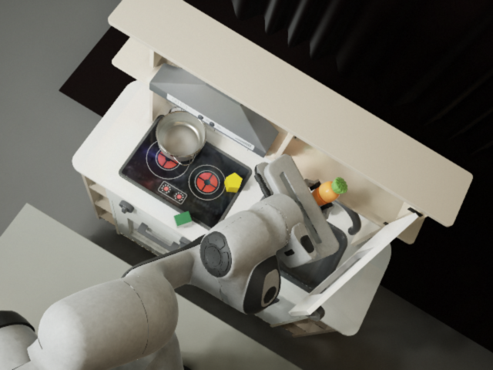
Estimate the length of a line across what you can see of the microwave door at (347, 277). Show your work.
Physical size ~ 27.4 cm
Edge pixels: (305, 315), (417, 215)
Size in pixels = sqrt((417 - 305)**2 + (315 - 215)**2) = 150 px
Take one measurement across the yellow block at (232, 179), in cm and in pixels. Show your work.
Physical size ~ 4.8 cm
Edge pixels: (229, 191), (235, 173)
Size in pixels = sqrt((235 - 229)**2 + (191 - 173)**2) = 19 px
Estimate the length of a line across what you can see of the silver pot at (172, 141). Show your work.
Physical size ~ 12.0 cm
Edge pixels: (158, 123), (200, 148)
Size in pixels = sqrt((200 - 158)**2 + (148 - 123)**2) = 49 px
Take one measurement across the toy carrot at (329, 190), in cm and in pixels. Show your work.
Physical size ~ 3.8 cm
Edge pixels: (325, 182), (335, 200)
Size in pixels = sqrt((335 - 325)**2 + (200 - 182)**2) = 21 px
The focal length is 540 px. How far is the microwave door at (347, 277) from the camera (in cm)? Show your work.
Depth = focal length * physical size / size in pixels = 540 * 27.4 / 150 = 98.6 cm
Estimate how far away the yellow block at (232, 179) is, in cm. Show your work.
Depth = focal length * physical size / size in pixels = 540 * 4.8 / 19 = 136.4 cm
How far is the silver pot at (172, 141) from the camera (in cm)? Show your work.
Depth = focal length * physical size / size in pixels = 540 * 12.0 / 49 = 132.2 cm
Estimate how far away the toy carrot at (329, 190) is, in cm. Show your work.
Depth = focal length * physical size / size in pixels = 540 * 3.8 / 21 = 97.7 cm
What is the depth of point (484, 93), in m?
1.886
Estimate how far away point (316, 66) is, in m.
2.136
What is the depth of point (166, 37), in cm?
98.6
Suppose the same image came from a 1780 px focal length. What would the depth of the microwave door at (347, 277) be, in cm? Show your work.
Depth = focal length * physical size / size in pixels = 1780 * 27.4 / 150 = 325.1 cm
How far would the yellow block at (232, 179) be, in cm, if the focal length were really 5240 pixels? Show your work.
Depth = focal length * physical size / size in pixels = 5240 * 4.8 / 19 = 1323.8 cm
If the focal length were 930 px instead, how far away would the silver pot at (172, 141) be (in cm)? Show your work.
Depth = focal length * physical size / size in pixels = 930 * 12.0 / 49 = 227.8 cm
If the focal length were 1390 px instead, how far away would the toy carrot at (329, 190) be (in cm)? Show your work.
Depth = focal length * physical size / size in pixels = 1390 * 3.8 / 21 = 251.5 cm
